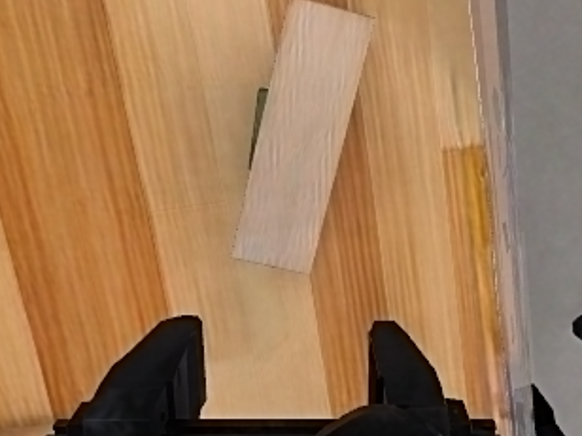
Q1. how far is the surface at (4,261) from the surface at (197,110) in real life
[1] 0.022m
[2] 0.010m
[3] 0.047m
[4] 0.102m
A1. [4]

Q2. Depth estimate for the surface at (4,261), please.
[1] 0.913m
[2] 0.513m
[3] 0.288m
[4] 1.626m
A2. [3]

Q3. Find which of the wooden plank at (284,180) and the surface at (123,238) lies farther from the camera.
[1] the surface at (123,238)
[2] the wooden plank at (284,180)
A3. [1]

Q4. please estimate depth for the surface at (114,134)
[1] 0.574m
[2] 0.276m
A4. [2]

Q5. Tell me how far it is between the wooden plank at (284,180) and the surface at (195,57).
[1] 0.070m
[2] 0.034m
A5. [1]

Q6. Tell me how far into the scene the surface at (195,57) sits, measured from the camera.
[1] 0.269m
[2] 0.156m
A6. [1]

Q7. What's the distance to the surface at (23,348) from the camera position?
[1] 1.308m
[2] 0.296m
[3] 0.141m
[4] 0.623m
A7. [2]

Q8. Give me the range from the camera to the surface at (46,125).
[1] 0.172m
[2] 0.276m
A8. [2]

